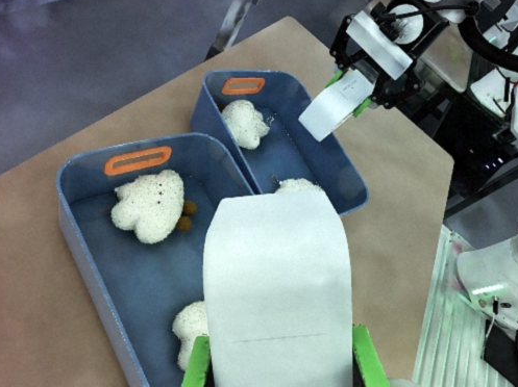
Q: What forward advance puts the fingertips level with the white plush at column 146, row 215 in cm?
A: 28.7
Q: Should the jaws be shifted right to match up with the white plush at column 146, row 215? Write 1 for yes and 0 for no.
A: 0
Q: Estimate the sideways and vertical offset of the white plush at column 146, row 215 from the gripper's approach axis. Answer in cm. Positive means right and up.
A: [-14.8, -3.9]
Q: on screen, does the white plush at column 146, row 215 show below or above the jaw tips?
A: above
